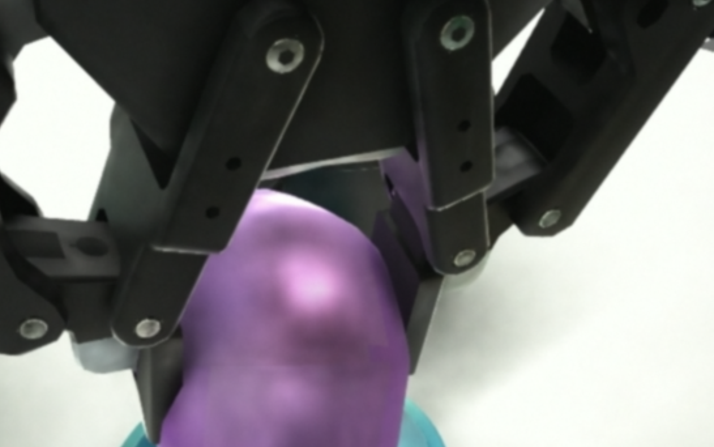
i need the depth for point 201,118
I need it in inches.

Its depth is about 4.5 in.

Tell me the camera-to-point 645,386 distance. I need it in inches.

Roughly 11.2 in.

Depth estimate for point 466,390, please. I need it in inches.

11.1 in.

